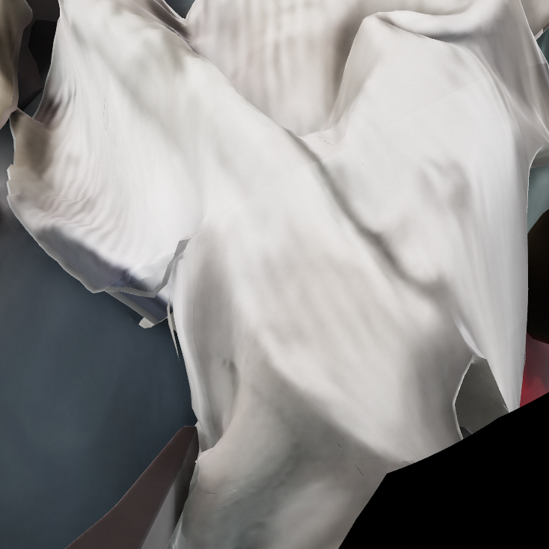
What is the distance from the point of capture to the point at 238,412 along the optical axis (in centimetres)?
10.6

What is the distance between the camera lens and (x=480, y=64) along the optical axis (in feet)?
0.351

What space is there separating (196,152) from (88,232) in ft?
0.101

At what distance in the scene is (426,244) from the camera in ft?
0.325

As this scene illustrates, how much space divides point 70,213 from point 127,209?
15 mm

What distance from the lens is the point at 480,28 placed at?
11.0 cm

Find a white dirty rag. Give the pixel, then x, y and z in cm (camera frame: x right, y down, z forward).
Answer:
[301,156], at (0.5, -1.9, 10.0)

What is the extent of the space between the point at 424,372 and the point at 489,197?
3.3cm

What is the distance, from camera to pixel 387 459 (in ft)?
0.362

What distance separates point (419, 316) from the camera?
0.321ft

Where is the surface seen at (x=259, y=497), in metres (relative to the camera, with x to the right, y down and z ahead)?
(-0.003, 0.041, 0.109)

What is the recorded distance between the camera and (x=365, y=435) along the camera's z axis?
107 mm

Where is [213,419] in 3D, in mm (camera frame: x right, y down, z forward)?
(-13, 31, 126)

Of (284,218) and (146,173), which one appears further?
(146,173)

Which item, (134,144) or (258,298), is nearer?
(258,298)

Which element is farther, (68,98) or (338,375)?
(68,98)

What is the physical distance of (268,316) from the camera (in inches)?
4.02

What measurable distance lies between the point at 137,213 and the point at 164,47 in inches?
1.26
